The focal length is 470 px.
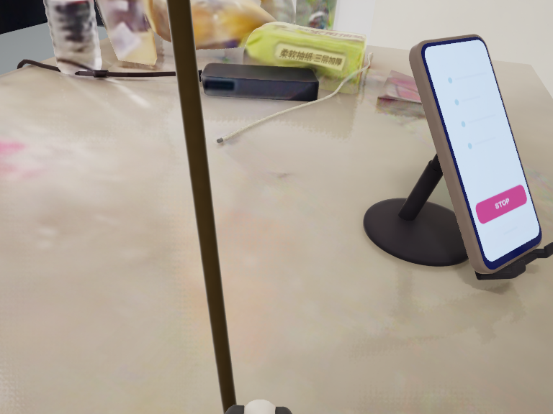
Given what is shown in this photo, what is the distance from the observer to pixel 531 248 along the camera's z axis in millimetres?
347

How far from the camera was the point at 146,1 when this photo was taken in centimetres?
71.4

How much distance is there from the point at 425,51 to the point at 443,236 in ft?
0.509

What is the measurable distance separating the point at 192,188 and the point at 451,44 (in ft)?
0.998

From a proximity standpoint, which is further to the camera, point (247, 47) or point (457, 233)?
point (247, 47)

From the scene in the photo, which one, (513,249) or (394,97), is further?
(394,97)

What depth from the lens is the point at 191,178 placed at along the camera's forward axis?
8.5 centimetres

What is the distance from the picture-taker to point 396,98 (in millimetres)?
677

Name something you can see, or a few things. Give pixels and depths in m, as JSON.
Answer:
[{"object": "black rectangular box", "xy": [226, 81], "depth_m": 0.655}, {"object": "black phone stand", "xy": [408, 229], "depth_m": 0.396}, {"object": "long dark brown rod", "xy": [187, 63], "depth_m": 0.075}]

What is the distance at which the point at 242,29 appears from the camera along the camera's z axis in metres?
0.771

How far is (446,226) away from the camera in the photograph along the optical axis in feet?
1.329

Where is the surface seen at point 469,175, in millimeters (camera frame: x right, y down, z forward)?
(134, -22, 323)

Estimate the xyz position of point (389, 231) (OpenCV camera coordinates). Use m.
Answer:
(0.095, 0.021, 0.393)

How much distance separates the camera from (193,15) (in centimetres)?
79.2

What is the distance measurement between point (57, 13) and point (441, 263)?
2.025 feet

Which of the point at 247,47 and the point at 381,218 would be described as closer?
the point at 381,218

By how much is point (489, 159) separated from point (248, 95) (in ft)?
1.327

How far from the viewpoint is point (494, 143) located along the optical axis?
341 mm
